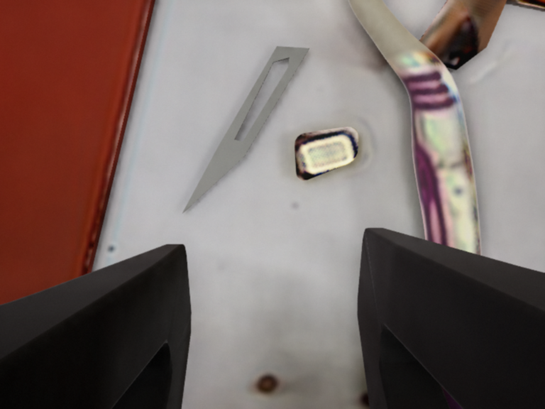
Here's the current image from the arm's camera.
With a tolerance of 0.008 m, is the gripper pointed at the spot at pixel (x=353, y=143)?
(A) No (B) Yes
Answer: A
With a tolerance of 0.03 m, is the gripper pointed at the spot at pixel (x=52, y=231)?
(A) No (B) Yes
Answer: A
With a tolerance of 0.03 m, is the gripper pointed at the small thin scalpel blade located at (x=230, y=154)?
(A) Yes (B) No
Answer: A
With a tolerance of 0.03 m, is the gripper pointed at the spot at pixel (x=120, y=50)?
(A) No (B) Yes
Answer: A
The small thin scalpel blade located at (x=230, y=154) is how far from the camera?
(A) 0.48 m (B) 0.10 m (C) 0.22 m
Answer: B
